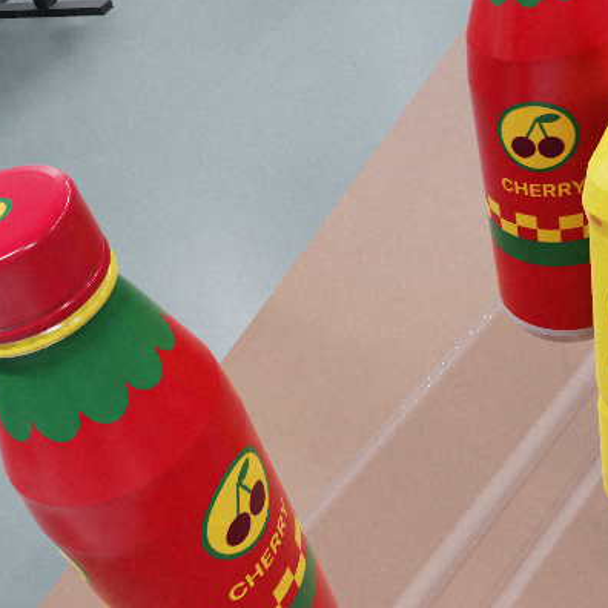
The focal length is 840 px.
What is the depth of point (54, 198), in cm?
16.1
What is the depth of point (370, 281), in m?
0.622
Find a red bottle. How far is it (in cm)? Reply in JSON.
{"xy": [77, 427], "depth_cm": 17.3}
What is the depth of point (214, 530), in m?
0.198
